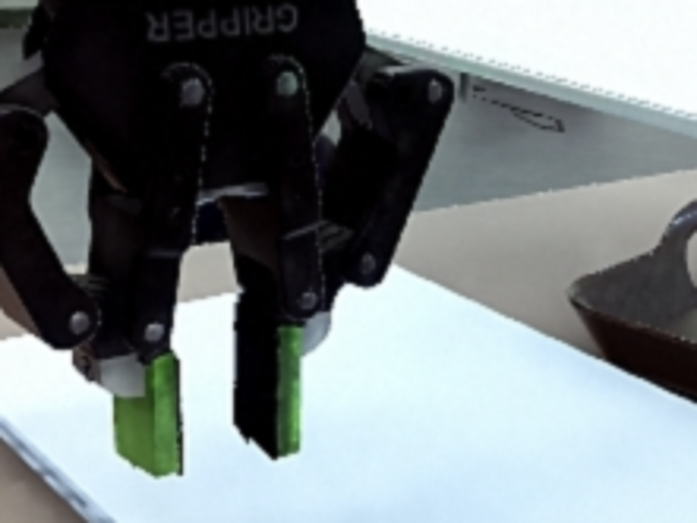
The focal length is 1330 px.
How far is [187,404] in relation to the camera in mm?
468

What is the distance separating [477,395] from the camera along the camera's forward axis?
18.90 inches

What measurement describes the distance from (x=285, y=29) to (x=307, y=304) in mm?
69

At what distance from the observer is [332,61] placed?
0.327 metres

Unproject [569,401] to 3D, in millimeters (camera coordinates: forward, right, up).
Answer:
(476, 80, -51)

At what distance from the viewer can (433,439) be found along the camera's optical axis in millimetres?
445

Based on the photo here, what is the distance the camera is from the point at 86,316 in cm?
30.3

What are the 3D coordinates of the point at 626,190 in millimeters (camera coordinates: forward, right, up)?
(794, 166, 42)

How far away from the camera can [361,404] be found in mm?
471

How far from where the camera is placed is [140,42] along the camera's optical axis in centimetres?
29.6

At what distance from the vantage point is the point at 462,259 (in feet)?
2.181

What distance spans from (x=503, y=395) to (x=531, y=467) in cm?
5.7

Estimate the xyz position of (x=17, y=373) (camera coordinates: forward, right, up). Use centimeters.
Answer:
(49.0, -12.1, -4.1)

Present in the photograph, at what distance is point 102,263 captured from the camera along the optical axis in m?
0.323
